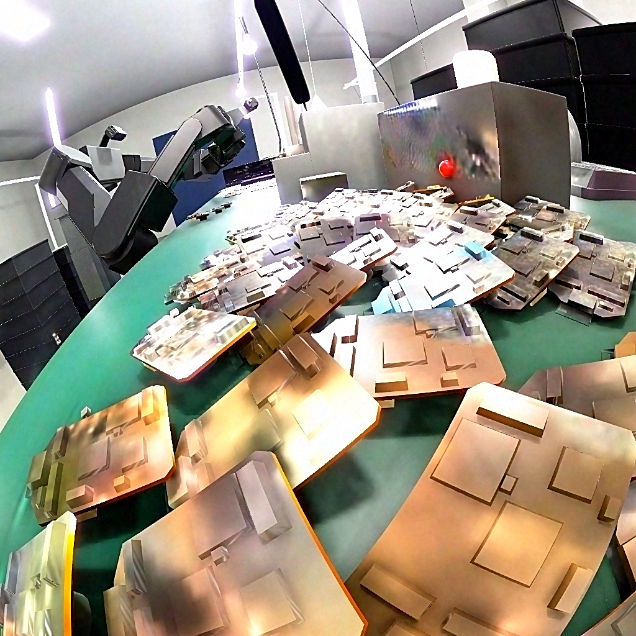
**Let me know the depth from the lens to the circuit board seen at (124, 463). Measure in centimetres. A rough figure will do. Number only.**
6

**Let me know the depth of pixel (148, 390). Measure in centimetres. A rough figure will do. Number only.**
9

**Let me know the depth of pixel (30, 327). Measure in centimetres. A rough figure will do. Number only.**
128

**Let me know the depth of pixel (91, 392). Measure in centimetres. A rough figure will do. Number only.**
12

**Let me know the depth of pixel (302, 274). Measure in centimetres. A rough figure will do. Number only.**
14

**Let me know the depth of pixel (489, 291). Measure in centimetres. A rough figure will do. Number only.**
10

